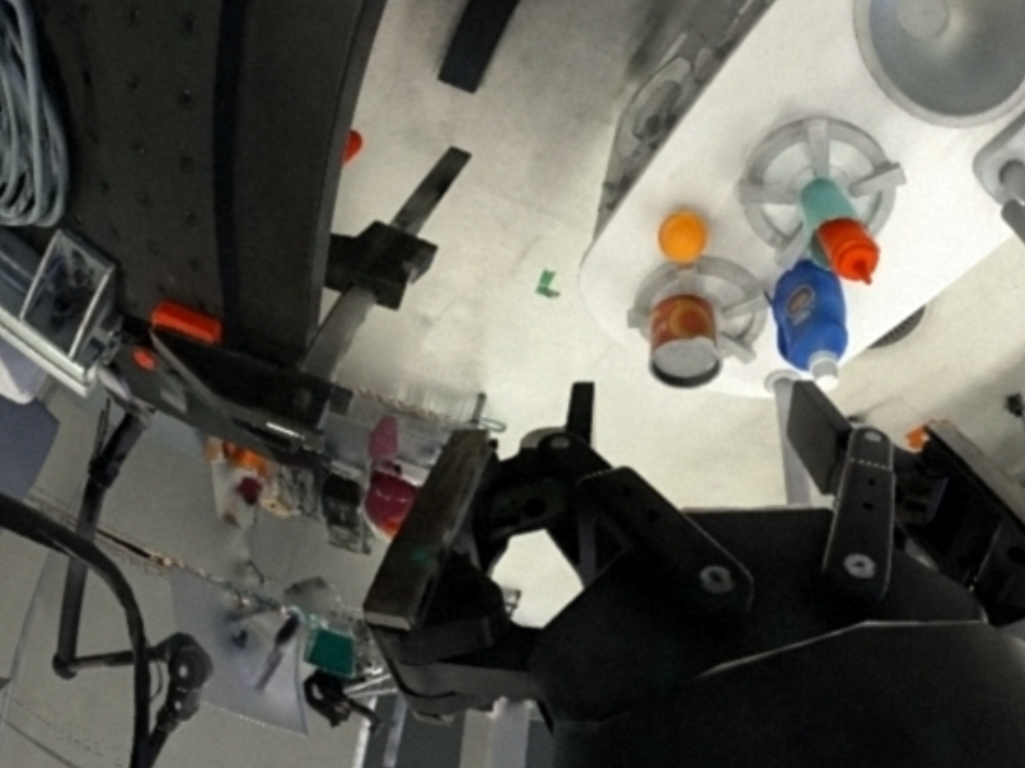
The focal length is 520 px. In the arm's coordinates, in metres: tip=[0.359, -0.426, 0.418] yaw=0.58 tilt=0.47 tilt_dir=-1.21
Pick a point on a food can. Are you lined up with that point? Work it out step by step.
Food can: pixel (677, 317)
Spot straight below the gripper: (677, 69)
Error right in the image: about 0.007 m
Error up in the image: about -0.167 m
Image right, in the arm's axes = (cos(yaw), sin(yaw)) = (cos(0.58), sin(0.58)) = (0.836, 0.548)
Image up, in the arm's axes = (-sin(yaw), cos(yaw)) = (-0.548, 0.836)
Move = error right * image right + error up * image up = 0.007 * (0.836, 0.548) + (-0.167) * (-0.548, 0.836) = (0.097, -0.136) m
Goal = tip + move = (0.359, -0.426) + (0.097, -0.136) = (0.456, -0.562) m
Distance to move = sqrt(0.097^2 + (-0.136)^2) = 0.167 m
Lined up (within 0.02 m)? 0.167 >= 0.02, so no
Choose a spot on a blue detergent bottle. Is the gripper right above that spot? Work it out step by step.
Blue detergent bottle: pixel (817, 295)
Spot straight below the gripper: (677, 69)
Error right in the image: about 0.122 m
Error up in the image: about -0.126 m
Image right, in the arm's axes = (cos(yaw), sin(yaw)) = (cos(0.58), sin(0.58)) = (0.836, 0.548)
Image up, in the arm's axes = (-sin(yaw), cos(yaw)) = (-0.548, 0.836)
Move = error right * image right + error up * image up = 0.122 * (0.836, 0.548) + (-0.126) * (-0.548, 0.836) = (0.171, -0.038) m
Goal = tip + move = (0.359, -0.426) + (0.171, -0.038) = (0.530, -0.464) m
Distance to move = sqrt(0.171^2 + (-0.038)^2) = 0.175 m
Lined up (within 0.02 m)? 0.175 >= 0.02, so no
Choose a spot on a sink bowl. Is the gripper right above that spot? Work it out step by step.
Sink bowl: pixel (955, 64)
Spot straight below the gripper: (677, 69)
Error right in the image: about 0.230 m
Error up in the image: about 0.070 m
Image right, in the arm's axes = (cos(yaw), sin(yaw)) = (cos(0.58), sin(0.58)) = (0.836, 0.548)
Image up, in the arm's axes = (-sin(yaw), cos(yaw)) = (-0.548, 0.836)
Move = error right * image right + error up * image up = 0.230 * (0.836, 0.548) + 0.070 * (-0.548, 0.836) = (0.154, 0.185) m
Goal = tip + move = (0.359, -0.426) + (0.154, 0.185) = (0.513, -0.241) m
Distance to move = sqrt(0.154^2 + 0.185^2) = 0.241 m
Lined up (within 0.02 m)? 0.241 >= 0.02, so no
